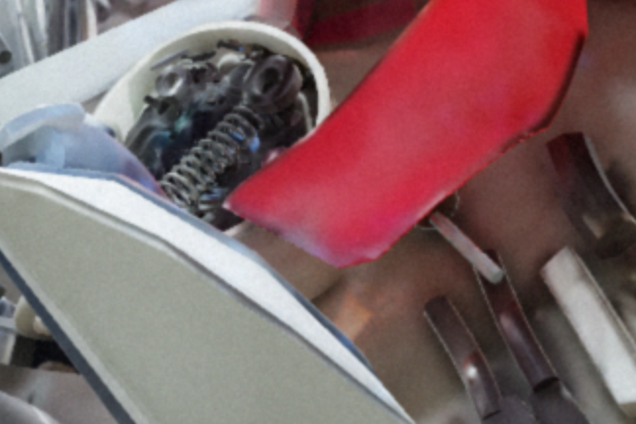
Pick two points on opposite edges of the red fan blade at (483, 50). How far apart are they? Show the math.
Real span ≈ 6.6 cm
Endpoints: (430, 1), (555, 117)
Apparent span = √((555 − 430)² + (117 − 1)²) = 171 px
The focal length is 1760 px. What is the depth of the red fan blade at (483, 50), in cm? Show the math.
Distance = focal length × real span / apparent span = 1760 × 6.6 / 171 = 67.9 cm
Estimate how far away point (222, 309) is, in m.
0.527
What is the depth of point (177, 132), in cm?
74.0
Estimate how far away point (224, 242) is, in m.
0.567
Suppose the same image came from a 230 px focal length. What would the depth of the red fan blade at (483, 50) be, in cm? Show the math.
Distance = focal length × real span / apparent span = 230 × 6.6 / 171 = 8.9 cm
